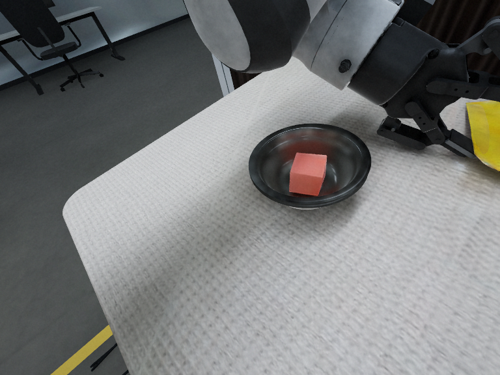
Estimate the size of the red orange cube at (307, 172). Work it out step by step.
Physical size ~ 4.9 cm
Opposite edges: (305, 194), (309, 153)
Size in the image = sqrt((309 - 305)**2 + (194 - 153)**2) = 41 px
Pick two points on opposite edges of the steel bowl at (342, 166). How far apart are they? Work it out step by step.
Physical size ~ 13.1 cm
Opposite edges: (248, 163), (370, 163)
Size in the image = 370 - 248 = 122 px
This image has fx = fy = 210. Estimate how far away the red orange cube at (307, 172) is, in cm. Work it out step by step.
Distance from the camera = focal length * physical size / size in the image = 210 * 4.9 / 41 = 25.1 cm
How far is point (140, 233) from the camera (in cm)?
27.8
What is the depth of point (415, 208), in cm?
23.2
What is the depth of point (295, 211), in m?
0.256
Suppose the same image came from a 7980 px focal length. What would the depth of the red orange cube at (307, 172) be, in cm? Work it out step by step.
Distance from the camera = focal length * physical size / size in the image = 7980 * 4.9 / 41 = 953.7 cm
